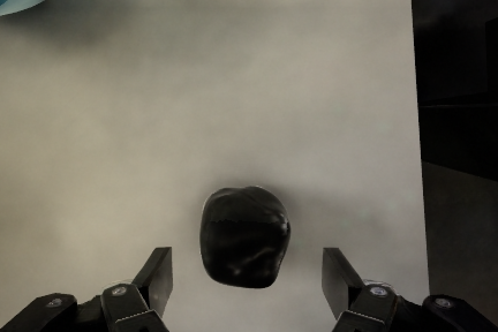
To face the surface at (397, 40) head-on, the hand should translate 94 mm to the right and 117 mm up.
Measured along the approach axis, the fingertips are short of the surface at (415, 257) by 58 mm.
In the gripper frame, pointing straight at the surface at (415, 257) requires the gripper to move down.
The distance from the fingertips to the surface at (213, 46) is 129 mm.
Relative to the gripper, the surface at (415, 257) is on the right.
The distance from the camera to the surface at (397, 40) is 202 mm.
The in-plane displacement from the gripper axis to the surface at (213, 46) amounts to 19 mm to the left and 113 mm up.
